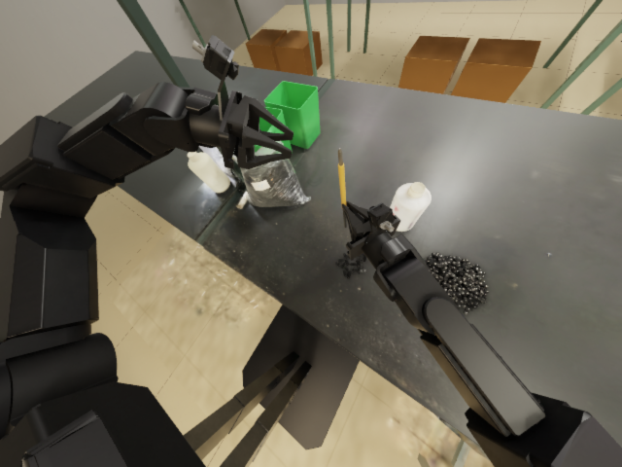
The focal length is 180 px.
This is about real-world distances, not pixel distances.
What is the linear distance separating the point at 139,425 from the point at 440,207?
87.7 cm

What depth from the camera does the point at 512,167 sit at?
66.7 cm

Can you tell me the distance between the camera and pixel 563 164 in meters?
0.639

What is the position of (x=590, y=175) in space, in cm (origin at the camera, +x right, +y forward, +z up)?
(94.0, 60.8, 19.4)

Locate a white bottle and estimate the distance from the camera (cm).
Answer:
(209,167), 75.3 cm

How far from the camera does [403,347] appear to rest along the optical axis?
1.674 feet

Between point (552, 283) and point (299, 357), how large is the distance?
119.2cm

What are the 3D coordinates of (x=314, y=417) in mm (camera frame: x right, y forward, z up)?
(19, 1032, -1051)

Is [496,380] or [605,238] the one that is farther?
[605,238]

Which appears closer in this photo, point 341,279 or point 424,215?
point 341,279

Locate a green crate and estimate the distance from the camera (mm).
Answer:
(298, 122), 757 mm

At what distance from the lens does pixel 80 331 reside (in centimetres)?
28.2

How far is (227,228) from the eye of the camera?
0.781m

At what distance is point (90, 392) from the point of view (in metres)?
0.235

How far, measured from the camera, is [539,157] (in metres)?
0.665

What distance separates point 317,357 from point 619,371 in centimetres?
109.6

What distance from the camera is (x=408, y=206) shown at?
504 millimetres

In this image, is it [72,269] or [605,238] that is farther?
[605,238]

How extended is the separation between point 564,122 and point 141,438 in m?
1.459
